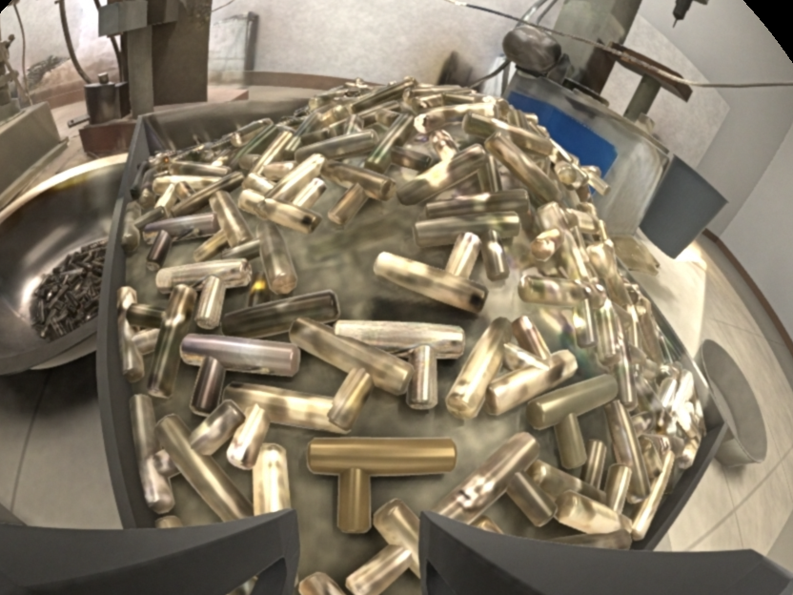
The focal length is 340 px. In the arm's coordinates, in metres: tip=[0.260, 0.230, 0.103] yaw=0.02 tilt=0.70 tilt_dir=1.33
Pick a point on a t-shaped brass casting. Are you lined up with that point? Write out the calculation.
T-shaped brass casting: pixel (355, 456)
Going straight down, the gripper lands at: (345, 539)
Offset right in the image ≈ 0.000 m
Offset up in the image ≈ 0.025 m
Image right, in the arm's axes = (cos(yaw), sin(yaw)) = (cos(0.02), sin(0.02)) = (1.000, 0.020)
Image up, in the arm's axes = (-sin(yaw), cos(yaw)) = (-0.020, 1.000)
Move = offset right · image right + offset up · image up = 0.000 · (1.000, 0.020) + 0.025 · (-0.020, 1.000) = (-0.001, 0.025) m
New position = tip + move = (0.260, 0.230) + (-0.001, 0.025) = (0.259, 0.255) m
Distance to move = √((-0.001)² + 0.025²) = 0.025 m
Lined up (within 0.02 m)? 0.025 ≥ 0.02, so no
